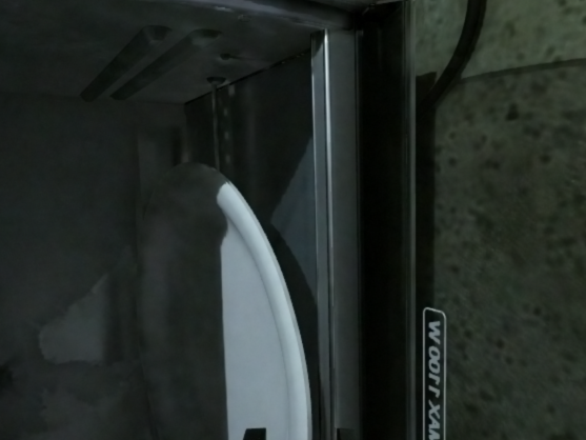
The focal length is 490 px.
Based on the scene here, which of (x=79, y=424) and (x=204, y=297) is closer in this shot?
(x=204, y=297)

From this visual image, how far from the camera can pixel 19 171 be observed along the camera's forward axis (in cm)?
33.5

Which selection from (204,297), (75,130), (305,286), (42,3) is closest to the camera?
(42,3)

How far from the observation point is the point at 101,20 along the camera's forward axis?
0.604ft

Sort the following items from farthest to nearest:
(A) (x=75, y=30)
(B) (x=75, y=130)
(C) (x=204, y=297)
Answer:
1. (B) (x=75, y=130)
2. (C) (x=204, y=297)
3. (A) (x=75, y=30)

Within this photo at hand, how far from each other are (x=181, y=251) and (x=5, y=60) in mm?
146

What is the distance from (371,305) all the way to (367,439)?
2.41 inches

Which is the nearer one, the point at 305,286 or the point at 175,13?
the point at 175,13

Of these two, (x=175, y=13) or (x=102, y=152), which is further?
(x=102, y=152)

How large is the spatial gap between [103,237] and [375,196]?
0.798 ft

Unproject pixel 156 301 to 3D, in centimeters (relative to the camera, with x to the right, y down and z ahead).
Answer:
(-10.0, 6.0, 36.4)

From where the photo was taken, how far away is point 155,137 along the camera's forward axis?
0.365 metres

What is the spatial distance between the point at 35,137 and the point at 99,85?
8.0 centimetres

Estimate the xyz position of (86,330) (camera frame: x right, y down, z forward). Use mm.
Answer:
(-152, 81, 369)

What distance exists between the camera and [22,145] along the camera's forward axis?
0.332 metres

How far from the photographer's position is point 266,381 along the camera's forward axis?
0.820ft

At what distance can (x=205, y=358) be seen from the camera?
31.3cm

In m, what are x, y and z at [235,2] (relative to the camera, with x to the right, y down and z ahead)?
(-0.020, -0.075, 0.175)

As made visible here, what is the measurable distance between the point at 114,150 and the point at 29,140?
52mm

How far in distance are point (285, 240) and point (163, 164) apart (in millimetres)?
153

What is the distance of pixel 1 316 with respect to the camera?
13.46 inches

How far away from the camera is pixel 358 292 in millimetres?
210

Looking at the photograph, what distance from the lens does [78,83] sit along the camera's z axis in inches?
11.64
